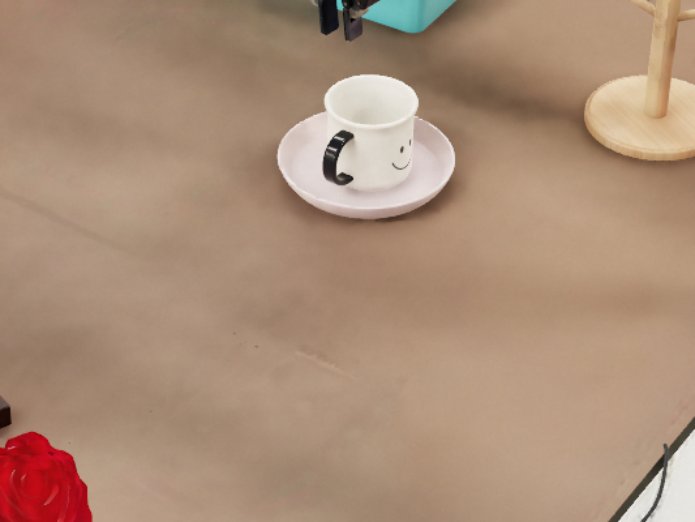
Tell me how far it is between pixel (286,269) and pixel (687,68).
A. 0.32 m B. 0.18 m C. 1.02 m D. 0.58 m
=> D. 0.58 m
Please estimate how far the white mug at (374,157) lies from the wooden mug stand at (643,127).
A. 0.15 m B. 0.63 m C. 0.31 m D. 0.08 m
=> C. 0.31 m
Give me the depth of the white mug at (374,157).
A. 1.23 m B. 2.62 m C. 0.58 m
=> B. 2.62 m
